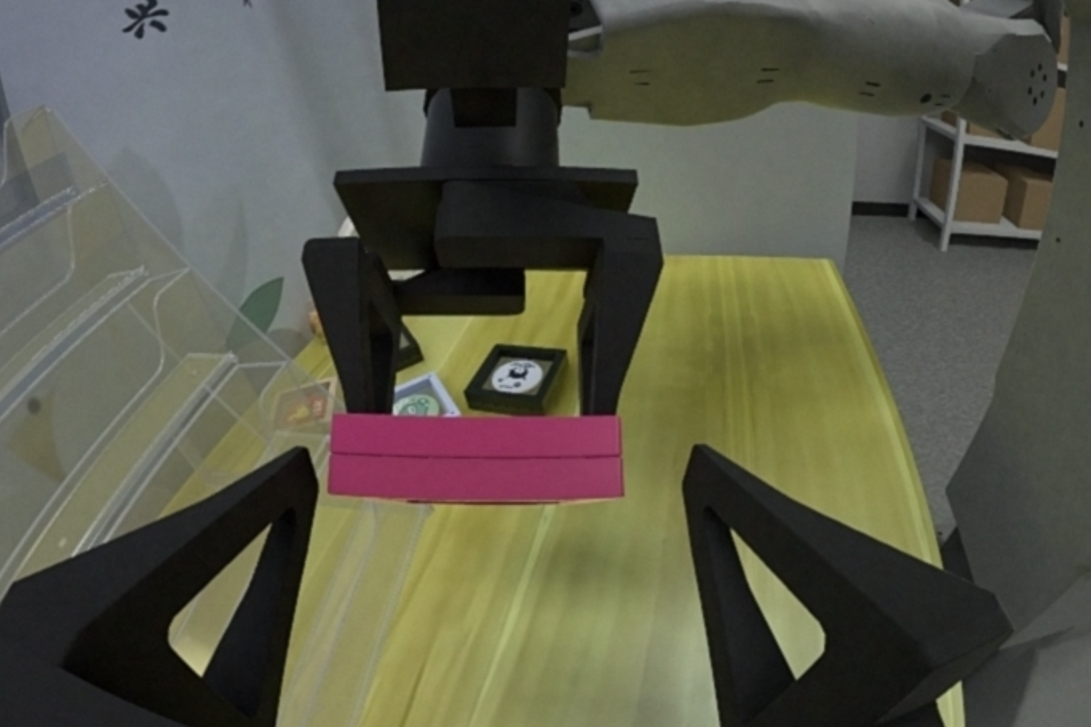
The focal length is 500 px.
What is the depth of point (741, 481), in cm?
8.6
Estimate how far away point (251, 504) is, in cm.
7.9
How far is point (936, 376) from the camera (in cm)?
125.1
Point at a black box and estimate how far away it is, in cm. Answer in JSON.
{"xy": [497, 389], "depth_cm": 40.6}
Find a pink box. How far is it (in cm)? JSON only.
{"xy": [574, 467], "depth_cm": 10.8}
